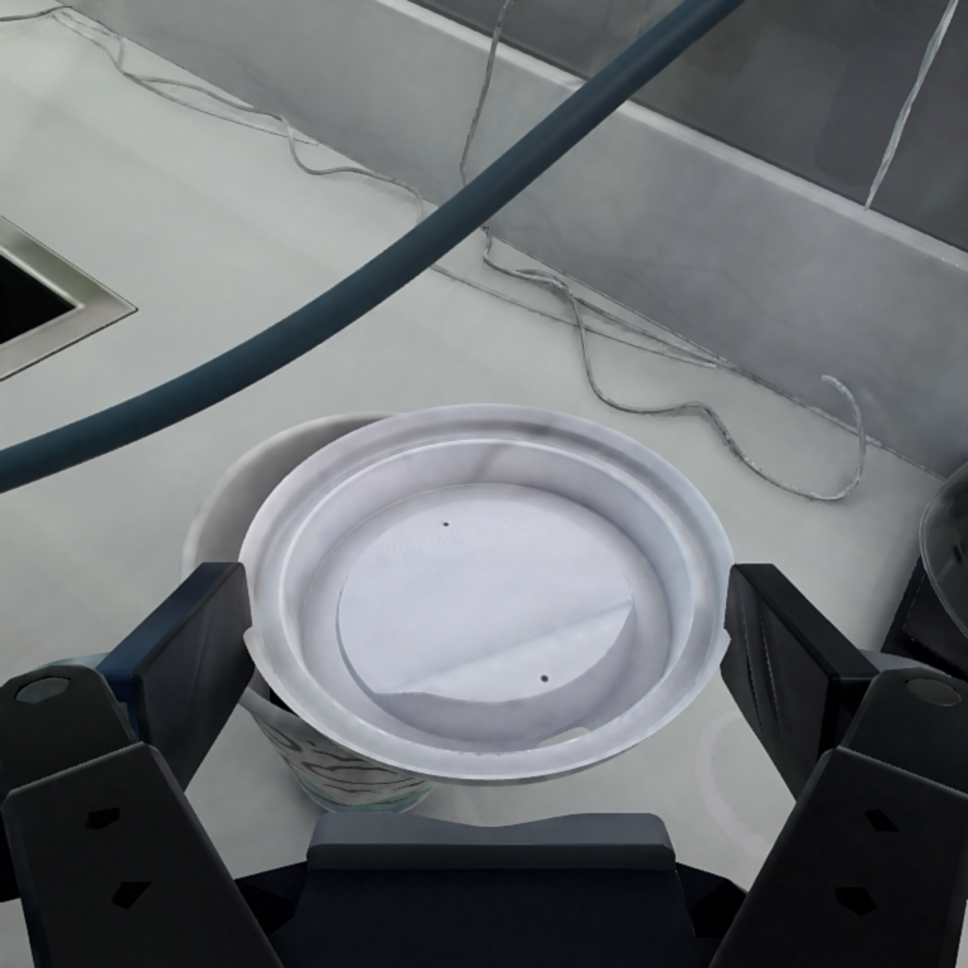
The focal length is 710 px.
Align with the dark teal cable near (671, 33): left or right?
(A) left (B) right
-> (B)
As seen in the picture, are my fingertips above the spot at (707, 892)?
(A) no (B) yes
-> (B)
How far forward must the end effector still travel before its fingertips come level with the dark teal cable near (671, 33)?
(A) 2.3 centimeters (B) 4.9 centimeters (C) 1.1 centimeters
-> (B)
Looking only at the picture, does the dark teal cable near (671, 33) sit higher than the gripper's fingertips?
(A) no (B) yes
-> (B)
